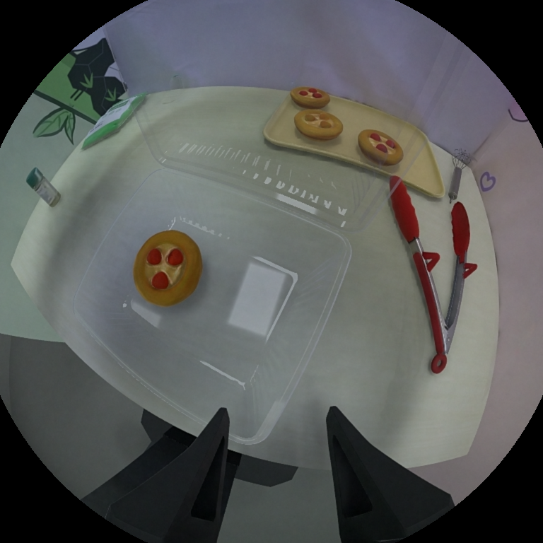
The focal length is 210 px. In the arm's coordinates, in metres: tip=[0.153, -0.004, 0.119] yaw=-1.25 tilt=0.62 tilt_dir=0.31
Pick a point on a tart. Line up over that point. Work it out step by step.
Tart: at (164, 254)
Going straight down, the gripper lands at: (276, 401)
Error right in the picture ≈ -0.103 m
Error up in the picture ≈ 0.111 m
Picture right, in the arm's axes = (cos(yaw), sin(yaw)) = (cos(-1.25), sin(-1.25)) = (0.315, -0.949)
Picture up, in the arm's axes = (-sin(yaw), cos(yaw)) = (0.949, 0.315)
Move = error right * picture right + error up * picture up = -0.103 * (0.315, -0.949) + 0.111 * (0.949, 0.315) = (0.073, 0.133) m
Target = tip + move = (0.153, -0.004) + (0.073, 0.133) = (0.226, 0.129) m
Distance to move = sqrt(0.073^2 + 0.133^2) = 0.152 m
Lined up before moving (within 0.02 m)? 0.152 >= 0.02, so no
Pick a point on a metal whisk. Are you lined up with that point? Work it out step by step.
Metal whisk: at (457, 174)
Going straight down, the gripper lands at: (276, 401)
Error right in the picture ≈ 0.336 m
Error up in the picture ≈ 0.281 m
Picture right, in the arm's axes = (cos(yaw), sin(yaw)) = (cos(-1.25), sin(-1.25)) = (0.315, -0.949)
Picture up, in the arm's axes = (-sin(yaw), cos(yaw)) = (0.949, 0.315)
Move = error right * picture right + error up * picture up = 0.336 * (0.315, -0.949) + 0.281 * (0.949, 0.315) = (0.373, -0.230) m
Target = tip + move = (0.153, -0.004) + (0.373, -0.230) = (0.526, -0.234) m
Distance to move = sqrt(0.373^2 + (-0.230)^2) = 0.438 m
Lined up (within 0.02 m)? 0.438 >= 0.02, so no
